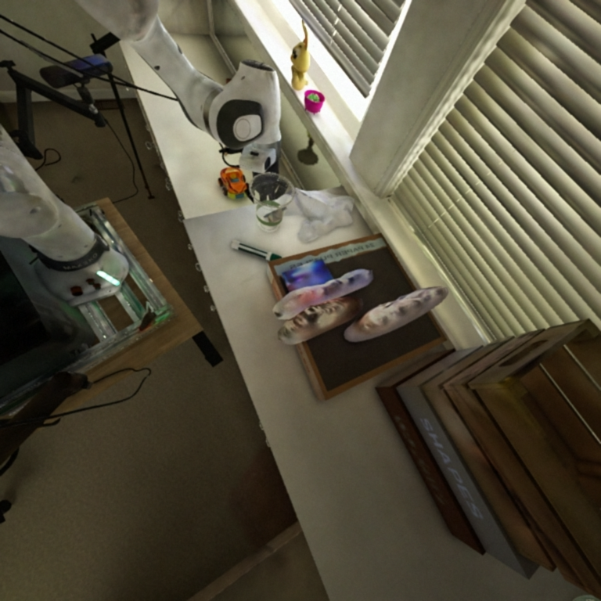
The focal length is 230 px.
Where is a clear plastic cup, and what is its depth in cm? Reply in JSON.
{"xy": [268, 192], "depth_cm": 53.7}
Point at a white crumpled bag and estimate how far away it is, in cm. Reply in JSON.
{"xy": [332, 216], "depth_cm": 60.9}
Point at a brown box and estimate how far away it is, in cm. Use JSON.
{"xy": [451, 502], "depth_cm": 38.0}
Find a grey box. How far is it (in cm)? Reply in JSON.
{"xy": [449, 460], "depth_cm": 36.2}
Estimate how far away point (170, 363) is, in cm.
138.6
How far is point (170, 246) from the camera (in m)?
1.665
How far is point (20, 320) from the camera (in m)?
0.468
